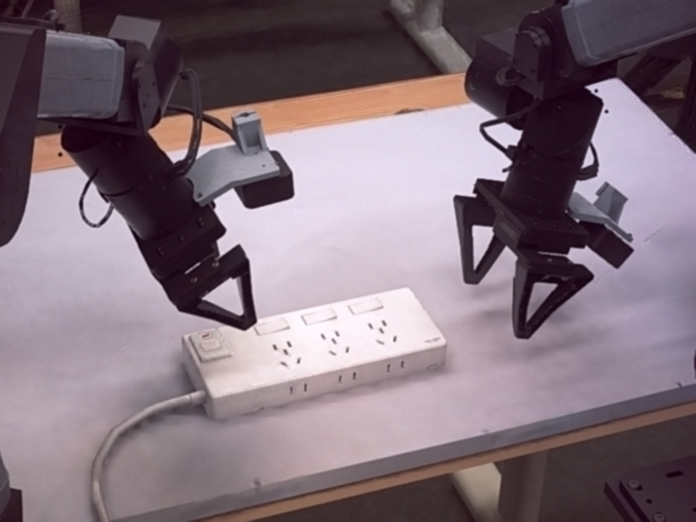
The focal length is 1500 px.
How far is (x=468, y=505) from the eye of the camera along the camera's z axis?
2058 mm

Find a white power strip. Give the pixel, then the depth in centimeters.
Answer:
(236,372), 125.4 centimeters

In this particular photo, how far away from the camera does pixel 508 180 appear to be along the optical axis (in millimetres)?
1274

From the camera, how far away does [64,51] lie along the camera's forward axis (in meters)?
0.940

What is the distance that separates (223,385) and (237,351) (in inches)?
1.82

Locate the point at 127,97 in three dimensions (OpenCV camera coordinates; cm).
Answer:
(-15.4, -11.4, 104.9)

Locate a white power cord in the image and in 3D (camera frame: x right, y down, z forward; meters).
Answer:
(101, 508), at (-0.187, 0.188, 1.141)

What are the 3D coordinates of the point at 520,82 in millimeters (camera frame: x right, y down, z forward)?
(141, -146, 1225)

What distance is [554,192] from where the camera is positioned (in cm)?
125.6

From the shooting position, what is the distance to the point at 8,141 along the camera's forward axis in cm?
82.3

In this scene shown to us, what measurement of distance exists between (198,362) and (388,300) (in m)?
0.188

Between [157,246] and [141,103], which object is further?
[157,246]

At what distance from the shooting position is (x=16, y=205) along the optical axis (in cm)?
84.9

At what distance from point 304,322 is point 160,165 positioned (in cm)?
24.2

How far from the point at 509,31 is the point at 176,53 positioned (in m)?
0.306

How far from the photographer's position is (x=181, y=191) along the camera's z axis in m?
1.154

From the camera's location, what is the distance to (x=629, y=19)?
1.120 meters

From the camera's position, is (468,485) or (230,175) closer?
(230,175)

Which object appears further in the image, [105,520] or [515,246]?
[515,246]
